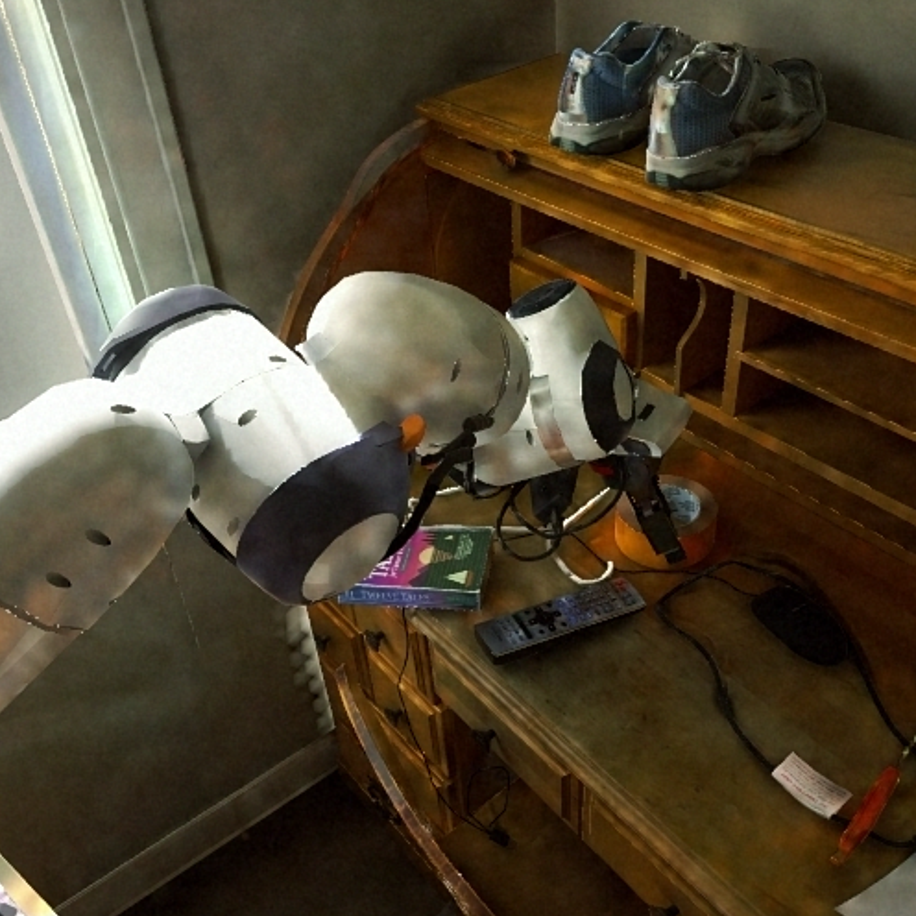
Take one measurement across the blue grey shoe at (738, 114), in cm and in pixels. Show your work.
Physical size ≈ 12.8 cm
Edges: (729, 184), (747, 46)
Size in the image = √((747 - 729)² + (184 - 46)²) = 139 px
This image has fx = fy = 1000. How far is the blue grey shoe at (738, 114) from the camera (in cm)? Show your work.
Distance from the camera = focal length · physical size / size in the image = 1000 · 12.8 / 139 = 92.1 cm
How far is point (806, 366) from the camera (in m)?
1.022
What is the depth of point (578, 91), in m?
1.008
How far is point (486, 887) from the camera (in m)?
1.248
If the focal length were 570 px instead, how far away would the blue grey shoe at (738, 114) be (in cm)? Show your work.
Distance from the camera = focal length · physical size / size in the image = 570 · 12.8 / 139 = 52.5 cm
